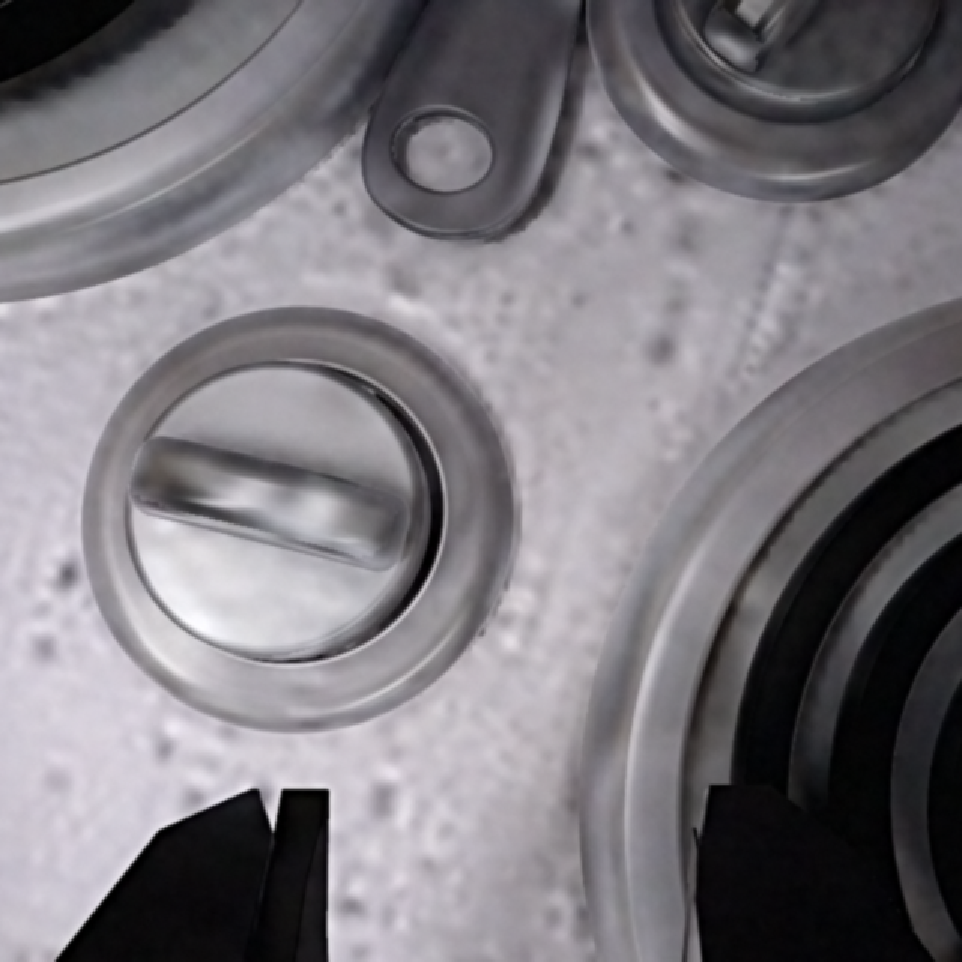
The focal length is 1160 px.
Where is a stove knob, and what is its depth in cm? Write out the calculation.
Location: (317, 522)
Edge pixels: (123, 510), (431, 510)
Apparent size = 431 - 123 = 308 px
True size ~ 3.6 cm
Distance = focal length * true size / apparent size = 1160 * 3.6 / 308 = 13.6 cm
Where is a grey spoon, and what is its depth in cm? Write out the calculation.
Location: (462, 77)
Edge pixels: (381, 91), (557, 130)
Apparent size = sqrt((557 - 381)**2 + (130 - 91)**2) = 180 px
True size ~ 2.4 cm
Distance = focal length * true size / apparent size = 1160 * 2.4 / 180 = 15.5 cm
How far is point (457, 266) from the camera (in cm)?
15.5
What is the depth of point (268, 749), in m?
0.15
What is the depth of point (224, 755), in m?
0.15
